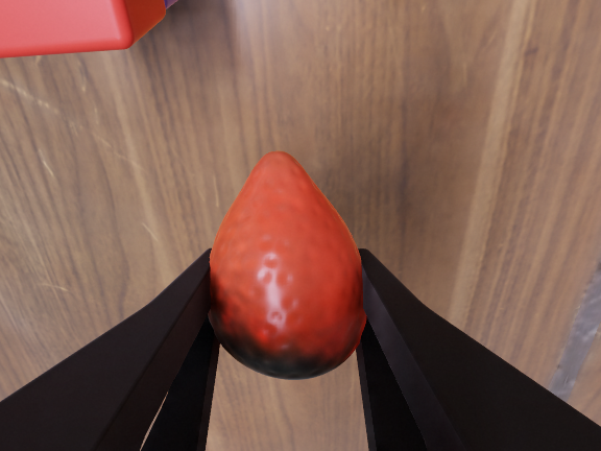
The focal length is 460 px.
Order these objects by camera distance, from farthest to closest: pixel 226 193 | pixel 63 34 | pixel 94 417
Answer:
1. pixel 226 193
2. pixel 63 34
3. pixel 94 417

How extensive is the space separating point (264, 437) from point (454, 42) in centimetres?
31.9

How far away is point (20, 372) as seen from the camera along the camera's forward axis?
322 mm

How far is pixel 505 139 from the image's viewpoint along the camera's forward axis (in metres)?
0.222

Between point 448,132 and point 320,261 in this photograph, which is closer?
point 320,261

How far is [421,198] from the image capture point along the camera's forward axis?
0.791ft

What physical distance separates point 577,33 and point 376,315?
0.578ft

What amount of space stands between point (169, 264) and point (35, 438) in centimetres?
22.2

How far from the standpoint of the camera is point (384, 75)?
20.4 centimetres

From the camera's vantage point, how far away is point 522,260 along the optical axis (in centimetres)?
26.5

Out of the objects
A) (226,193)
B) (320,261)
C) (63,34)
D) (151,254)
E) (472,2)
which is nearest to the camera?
(320,261)

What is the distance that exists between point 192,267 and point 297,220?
2.6cm

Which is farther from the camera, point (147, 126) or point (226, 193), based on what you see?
point (226, 193)

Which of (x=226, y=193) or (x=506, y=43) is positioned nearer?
(x=506, y=43)

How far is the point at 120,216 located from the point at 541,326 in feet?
0.871

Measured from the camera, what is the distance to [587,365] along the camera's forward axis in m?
0.318

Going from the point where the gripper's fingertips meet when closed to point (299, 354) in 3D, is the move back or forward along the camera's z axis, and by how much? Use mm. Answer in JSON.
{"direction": "back", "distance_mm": 25}

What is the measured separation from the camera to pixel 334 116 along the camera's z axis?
21.5 cm

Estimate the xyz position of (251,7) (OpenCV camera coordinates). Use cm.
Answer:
(-2.0, -9.0, 18.8)

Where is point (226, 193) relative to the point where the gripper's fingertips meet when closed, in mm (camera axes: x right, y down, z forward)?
(-35, -27, 120)

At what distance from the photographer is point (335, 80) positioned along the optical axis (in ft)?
0.674

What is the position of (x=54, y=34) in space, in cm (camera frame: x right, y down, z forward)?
(-6.2, -4.8, 11.4)

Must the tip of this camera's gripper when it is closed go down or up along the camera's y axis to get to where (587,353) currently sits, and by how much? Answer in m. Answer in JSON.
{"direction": "down", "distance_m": 0.075}

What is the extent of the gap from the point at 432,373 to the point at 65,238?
245mm

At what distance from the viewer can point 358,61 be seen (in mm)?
201

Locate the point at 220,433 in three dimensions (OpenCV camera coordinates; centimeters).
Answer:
(-6.5, 16.8, 36.6)

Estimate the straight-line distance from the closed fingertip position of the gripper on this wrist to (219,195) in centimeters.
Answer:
12.9
